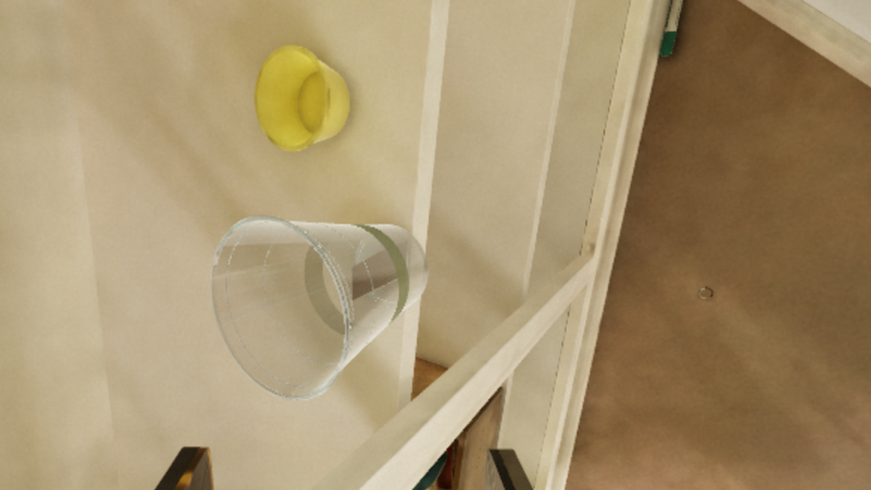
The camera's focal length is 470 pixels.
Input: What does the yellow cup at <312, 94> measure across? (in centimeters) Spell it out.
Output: six centimetres
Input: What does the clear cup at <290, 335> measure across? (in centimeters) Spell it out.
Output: ten centimetres
